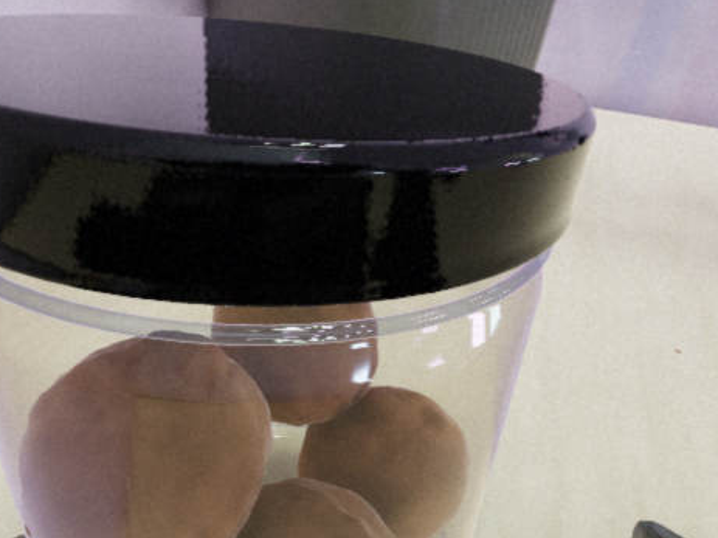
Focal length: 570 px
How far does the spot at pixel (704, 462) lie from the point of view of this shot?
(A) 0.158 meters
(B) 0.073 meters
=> (A)
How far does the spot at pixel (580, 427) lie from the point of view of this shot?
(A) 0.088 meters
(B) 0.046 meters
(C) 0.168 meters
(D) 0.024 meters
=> (C)
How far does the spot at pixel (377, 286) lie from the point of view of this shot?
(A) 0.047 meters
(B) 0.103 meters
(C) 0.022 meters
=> (A)
